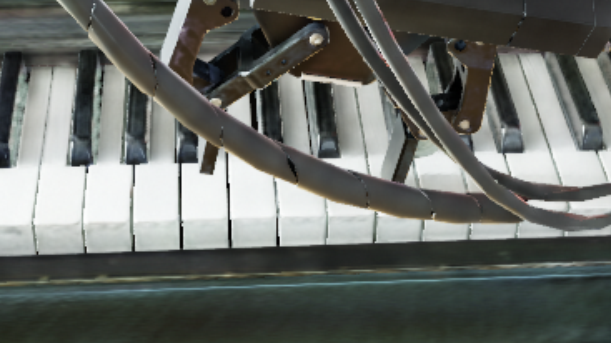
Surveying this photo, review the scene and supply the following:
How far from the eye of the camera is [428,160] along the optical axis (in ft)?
2.558

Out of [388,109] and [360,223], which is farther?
[388,109]

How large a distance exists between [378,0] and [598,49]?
0.300 feet

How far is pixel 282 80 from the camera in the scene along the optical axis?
0.842 metres

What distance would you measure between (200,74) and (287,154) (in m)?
0.243

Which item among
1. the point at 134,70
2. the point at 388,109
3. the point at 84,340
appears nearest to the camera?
the point at 134,70

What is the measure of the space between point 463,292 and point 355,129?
112 millimetres

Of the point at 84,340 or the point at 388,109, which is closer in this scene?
the point at 84,340

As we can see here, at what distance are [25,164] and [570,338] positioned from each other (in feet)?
0.944

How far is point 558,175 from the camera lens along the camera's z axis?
0.775 meters

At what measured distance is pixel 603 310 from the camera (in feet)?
2.484

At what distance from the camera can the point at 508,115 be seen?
794 mm

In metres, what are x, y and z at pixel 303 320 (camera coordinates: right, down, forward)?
(-0.001, 0.073, 0.748)

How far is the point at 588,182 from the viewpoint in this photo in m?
0.766

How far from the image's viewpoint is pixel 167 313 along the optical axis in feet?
2.425

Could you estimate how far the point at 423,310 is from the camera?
0.749m

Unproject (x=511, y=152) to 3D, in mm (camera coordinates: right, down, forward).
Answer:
(105, -10, 788)

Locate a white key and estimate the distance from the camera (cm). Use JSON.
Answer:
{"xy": [162, 208], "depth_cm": 74.3}
